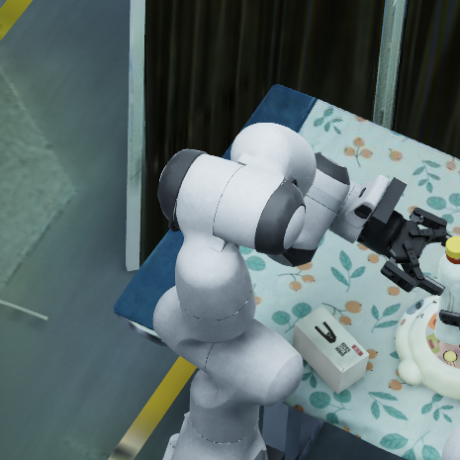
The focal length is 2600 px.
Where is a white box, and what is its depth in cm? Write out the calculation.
Location: (321, 328)
Opposite edges: (301, 319), (358, 379)
Span in the image = √((358 - 301)² + (379 - 319)²) = 83 px
True span ≈ 13.9 cm
Distance from the camera = focal length · true span / span in the image = 2600 · 13.9 / 83 = 435.4 cm
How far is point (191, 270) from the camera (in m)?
3.70
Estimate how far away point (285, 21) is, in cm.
492.7
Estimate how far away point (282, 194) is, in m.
3.68
